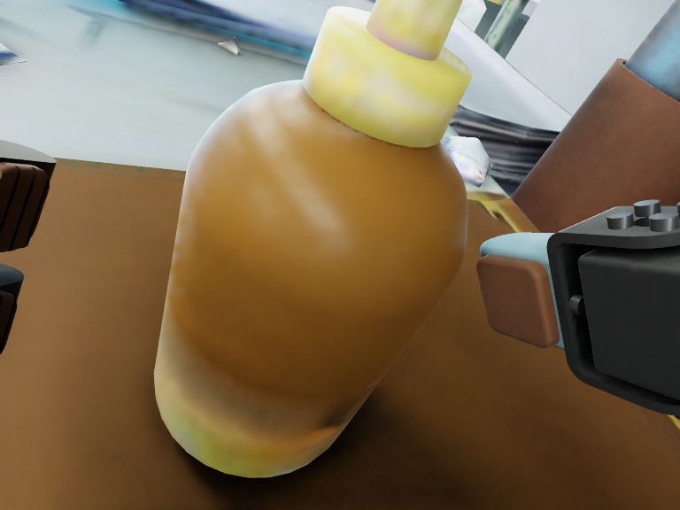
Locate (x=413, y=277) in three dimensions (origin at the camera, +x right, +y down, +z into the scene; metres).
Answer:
(0.014, 0.004, 0.085)

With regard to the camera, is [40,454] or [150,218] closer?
[40,454]

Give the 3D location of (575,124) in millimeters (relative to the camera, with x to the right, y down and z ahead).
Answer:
(261, -144, 492)

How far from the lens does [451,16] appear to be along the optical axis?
0.252 ft

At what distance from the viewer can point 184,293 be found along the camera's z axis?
0.099 metres

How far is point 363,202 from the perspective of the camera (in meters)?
0.078

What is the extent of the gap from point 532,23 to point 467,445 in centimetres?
160.5

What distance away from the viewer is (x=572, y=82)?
1314 mm

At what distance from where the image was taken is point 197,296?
0.095m

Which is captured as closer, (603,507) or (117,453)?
(117,453)

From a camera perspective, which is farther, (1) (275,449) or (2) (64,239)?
(2) (64,239)

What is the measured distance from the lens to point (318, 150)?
8.0cm

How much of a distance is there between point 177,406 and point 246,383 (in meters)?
0.033

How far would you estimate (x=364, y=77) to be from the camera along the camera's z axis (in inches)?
2.95

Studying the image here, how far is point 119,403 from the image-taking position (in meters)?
0.142

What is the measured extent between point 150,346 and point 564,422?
0.183 meters

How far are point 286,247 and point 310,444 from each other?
0.070 meters
